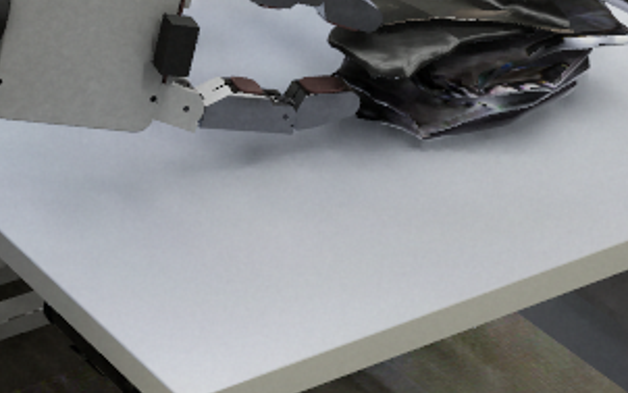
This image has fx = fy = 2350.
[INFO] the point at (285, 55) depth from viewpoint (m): 1.99
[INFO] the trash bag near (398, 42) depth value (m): 1.81
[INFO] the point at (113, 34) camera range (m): 1.72
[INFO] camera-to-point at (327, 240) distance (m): 1.70
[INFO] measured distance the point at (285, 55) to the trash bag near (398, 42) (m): 0.20
